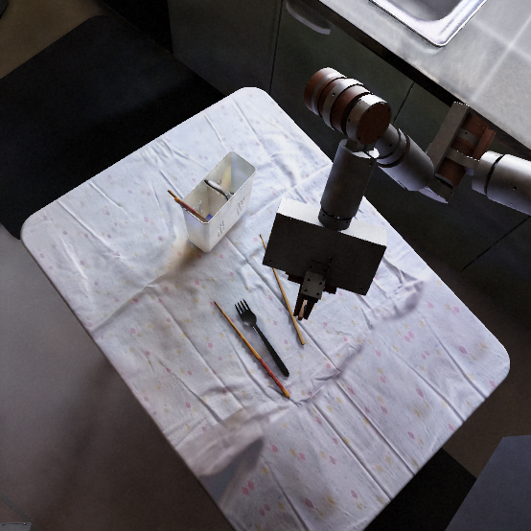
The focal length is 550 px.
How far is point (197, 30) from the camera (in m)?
1.794
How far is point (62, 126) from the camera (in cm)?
199.7
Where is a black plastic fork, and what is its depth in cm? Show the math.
Pixel: (245, 318)
Edges: (237, 302), (289, 374)
Span in pixels = √((289 - 237)² + (374 - 302)²) = 89 px
Real span ≈ 17.1 cm
Distance = focal length · real span / span in pixels = 550 · 17.1 / 89 = 105.7 cm
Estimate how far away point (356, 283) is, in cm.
71.6
